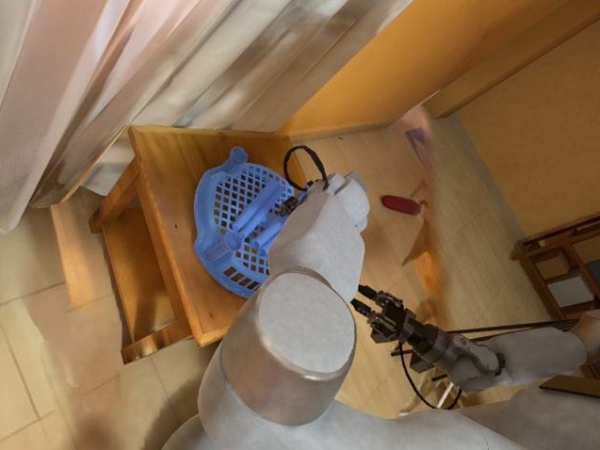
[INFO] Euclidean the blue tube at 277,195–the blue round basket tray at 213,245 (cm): 20
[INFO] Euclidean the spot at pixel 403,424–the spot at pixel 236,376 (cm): 14
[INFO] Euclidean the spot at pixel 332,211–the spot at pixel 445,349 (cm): 53
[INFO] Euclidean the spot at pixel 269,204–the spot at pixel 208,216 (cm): 15
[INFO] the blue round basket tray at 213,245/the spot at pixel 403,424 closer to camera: spot at pixel 403,424
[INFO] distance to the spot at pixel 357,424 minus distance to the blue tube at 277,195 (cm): -63
